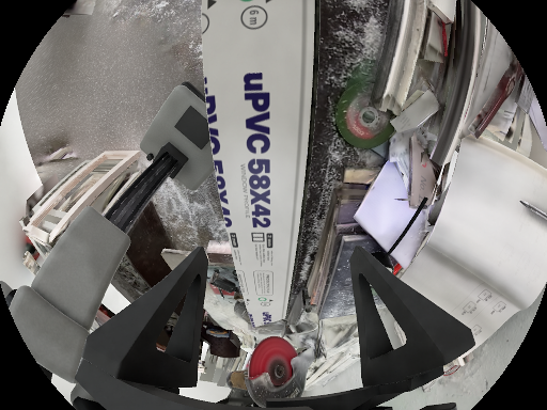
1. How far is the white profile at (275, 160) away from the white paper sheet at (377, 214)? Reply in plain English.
approx 18.3 centimeters
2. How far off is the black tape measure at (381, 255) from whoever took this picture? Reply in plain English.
Somewhere near 24.6 centimeters.
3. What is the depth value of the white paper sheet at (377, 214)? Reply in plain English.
It's 23.0 centimeters away.
